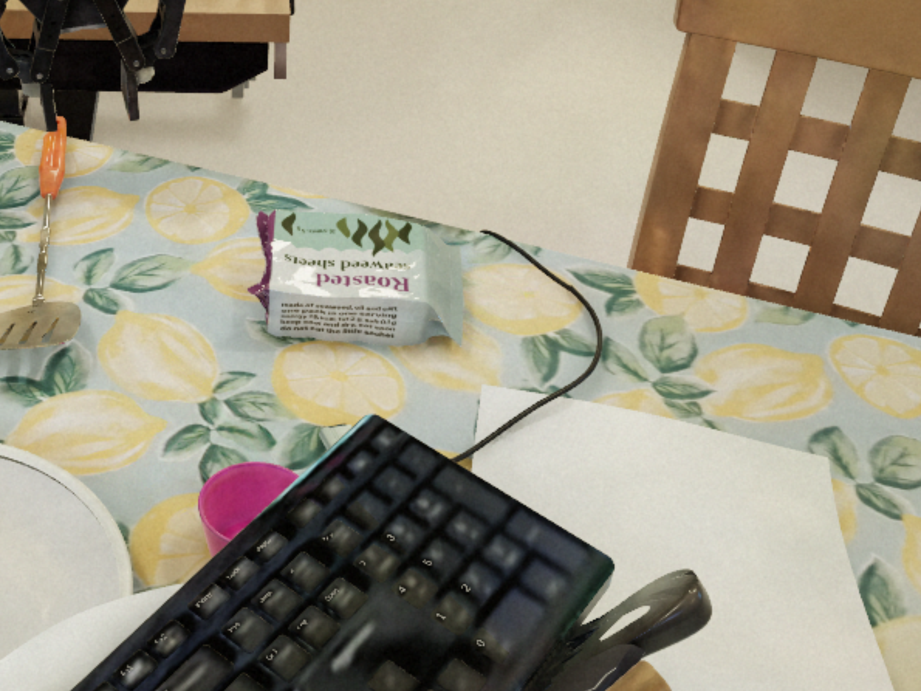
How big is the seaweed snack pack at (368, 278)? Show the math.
True size ≈ 12.7 cm
Endpoints: (264, 270), (462, 287)
Size in pixels = √((462 − 264)² + (287 − 270)²) = 199 px
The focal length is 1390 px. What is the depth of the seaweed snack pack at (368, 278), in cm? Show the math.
Depth = focal length × true size / size in pixels = 1390 × 12.7 / 199 = 88.7 cm
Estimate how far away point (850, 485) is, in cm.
77.0
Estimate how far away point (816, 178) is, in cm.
244.5
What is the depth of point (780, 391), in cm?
83.3
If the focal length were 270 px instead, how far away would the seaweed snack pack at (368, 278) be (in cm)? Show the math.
Depth = focal length × true size / size in pixels = 270 × 12.7 / 199 = 17.2 cm
